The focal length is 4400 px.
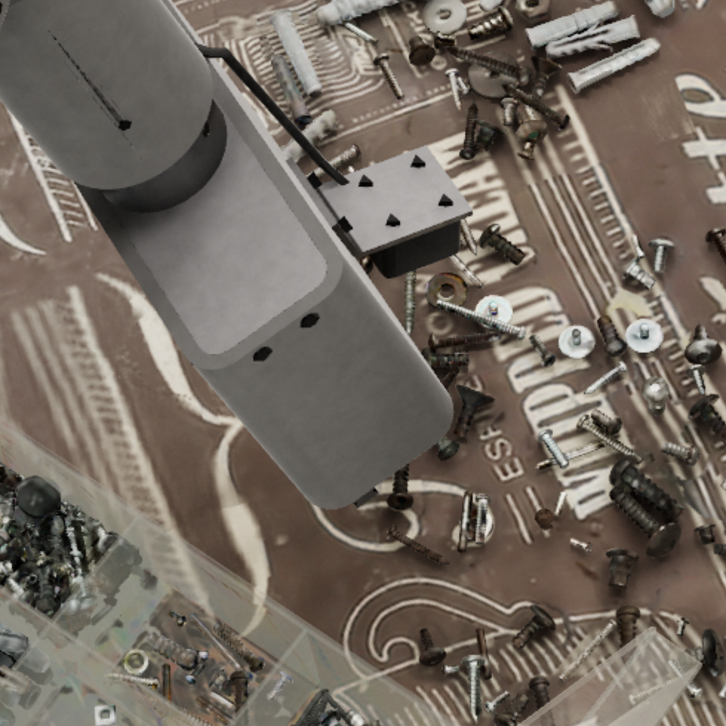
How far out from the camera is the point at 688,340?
130.2 cm

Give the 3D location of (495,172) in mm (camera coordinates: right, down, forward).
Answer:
(40, -58, 1332)

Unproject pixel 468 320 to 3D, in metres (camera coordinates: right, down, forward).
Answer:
(0.032, -0.013, 1.312)

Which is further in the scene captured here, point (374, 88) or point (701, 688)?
point (374, 88)

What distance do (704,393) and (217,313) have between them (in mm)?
234

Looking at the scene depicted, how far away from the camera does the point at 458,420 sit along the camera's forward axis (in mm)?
1292

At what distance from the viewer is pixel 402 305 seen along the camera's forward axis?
51.81 inches

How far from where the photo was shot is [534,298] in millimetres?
1313

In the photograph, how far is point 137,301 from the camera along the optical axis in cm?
132.5

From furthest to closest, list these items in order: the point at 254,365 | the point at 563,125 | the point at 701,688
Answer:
1. the point at 563,125
2. the point at 701,688
3. the point at 254,365

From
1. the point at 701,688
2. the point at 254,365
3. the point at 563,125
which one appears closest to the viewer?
the point at 254,365

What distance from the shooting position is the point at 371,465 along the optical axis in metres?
1.150

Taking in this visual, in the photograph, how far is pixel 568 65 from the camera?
1.346 m

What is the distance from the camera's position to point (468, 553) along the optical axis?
1.279 meters

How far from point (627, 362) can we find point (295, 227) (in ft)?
0.728

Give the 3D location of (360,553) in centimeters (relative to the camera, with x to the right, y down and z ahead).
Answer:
(-0.1, 5.5, 128.2)

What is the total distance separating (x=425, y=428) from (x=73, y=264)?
21.5cm

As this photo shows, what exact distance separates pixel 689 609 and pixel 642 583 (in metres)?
0.016

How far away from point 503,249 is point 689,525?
104 millimetres

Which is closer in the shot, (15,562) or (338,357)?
(338,357)

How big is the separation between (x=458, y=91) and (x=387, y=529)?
0.145 metres

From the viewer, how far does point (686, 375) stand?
1.297m

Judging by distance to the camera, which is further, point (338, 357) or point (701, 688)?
point (701, 688)
